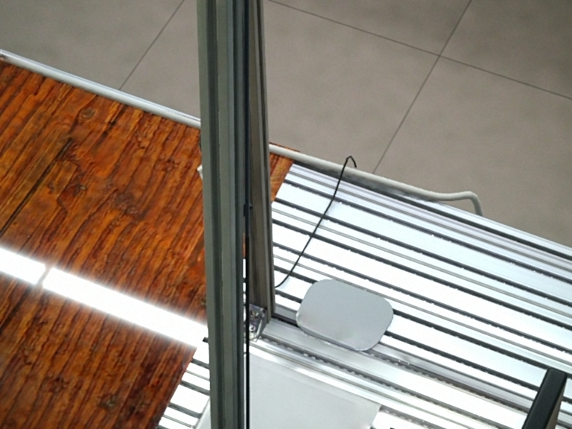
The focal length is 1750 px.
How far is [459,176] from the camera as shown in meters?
3.708

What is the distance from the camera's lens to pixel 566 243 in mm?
3594

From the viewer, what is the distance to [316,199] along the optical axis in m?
2.680

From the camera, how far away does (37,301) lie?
2.548 metres

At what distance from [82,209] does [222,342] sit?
2.781ft

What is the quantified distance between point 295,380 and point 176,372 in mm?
168

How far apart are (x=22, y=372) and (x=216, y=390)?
2.048ft

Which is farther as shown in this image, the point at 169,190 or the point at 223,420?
the point at 169,190

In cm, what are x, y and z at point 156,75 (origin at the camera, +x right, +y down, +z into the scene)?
(-28.7, -30.8, 388.3)

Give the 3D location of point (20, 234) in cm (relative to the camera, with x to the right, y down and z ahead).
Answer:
(-39.9, 3.0, 262.7)

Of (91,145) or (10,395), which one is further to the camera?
(91,145)

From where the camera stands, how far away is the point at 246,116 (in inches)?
63.08

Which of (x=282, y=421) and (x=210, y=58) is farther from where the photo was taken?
(x=282, y=421)

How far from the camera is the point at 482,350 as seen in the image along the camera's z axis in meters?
2.505

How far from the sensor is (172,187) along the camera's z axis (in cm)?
269.1

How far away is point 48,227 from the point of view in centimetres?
263.6

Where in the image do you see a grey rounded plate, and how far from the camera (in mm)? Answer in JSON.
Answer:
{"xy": [335, 312], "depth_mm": 2540}

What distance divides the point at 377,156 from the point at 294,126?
0.648ft
